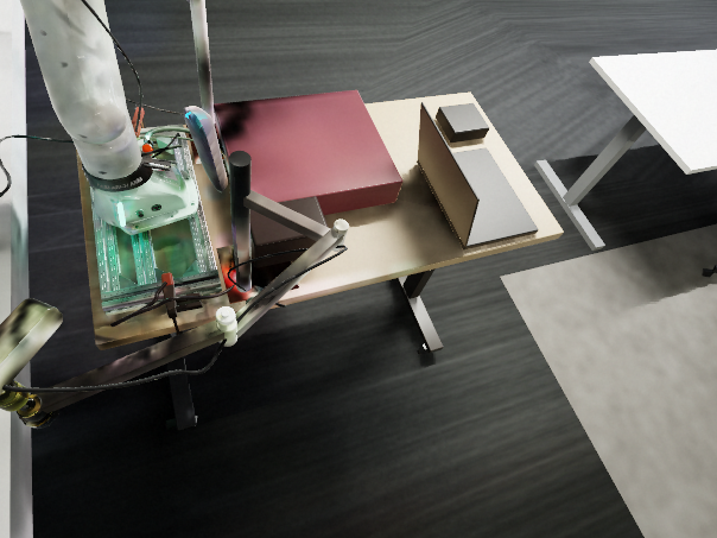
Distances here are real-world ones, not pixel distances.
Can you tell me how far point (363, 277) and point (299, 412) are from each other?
3.127ft

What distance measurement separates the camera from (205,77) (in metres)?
1.17

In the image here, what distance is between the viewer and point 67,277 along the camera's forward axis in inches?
77.97

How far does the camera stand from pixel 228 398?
6.085ft

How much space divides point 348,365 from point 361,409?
193 millimetres

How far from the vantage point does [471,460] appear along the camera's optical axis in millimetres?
1916

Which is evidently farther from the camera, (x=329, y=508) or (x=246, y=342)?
(x=246, y=342)

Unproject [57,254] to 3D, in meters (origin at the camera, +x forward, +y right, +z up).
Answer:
(2.024, -1.310, 0.062)

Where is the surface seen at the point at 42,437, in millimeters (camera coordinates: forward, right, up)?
(1661, -1126, -600)

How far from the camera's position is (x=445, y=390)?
80.74 inches

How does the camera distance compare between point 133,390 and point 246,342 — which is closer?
point 133,390

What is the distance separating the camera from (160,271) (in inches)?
40.30

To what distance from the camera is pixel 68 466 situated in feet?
5.36

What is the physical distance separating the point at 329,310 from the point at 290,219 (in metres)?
1.39

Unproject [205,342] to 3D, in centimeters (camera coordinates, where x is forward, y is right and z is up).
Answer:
(59.5, -19.4, -9.4)

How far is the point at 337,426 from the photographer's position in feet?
6.17

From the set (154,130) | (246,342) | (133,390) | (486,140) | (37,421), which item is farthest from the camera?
(246,342)

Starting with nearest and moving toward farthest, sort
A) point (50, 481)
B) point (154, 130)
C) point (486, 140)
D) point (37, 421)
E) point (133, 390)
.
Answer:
point (37, 421), point (154, 130), point (486, 140), point (50, 481), point (133, 390)

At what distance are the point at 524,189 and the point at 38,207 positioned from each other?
209.0 centimetres

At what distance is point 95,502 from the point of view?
1.59 m

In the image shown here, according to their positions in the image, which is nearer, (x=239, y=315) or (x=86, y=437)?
(x=239, y=315)

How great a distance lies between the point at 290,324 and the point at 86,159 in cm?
127.9

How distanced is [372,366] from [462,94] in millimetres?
1153
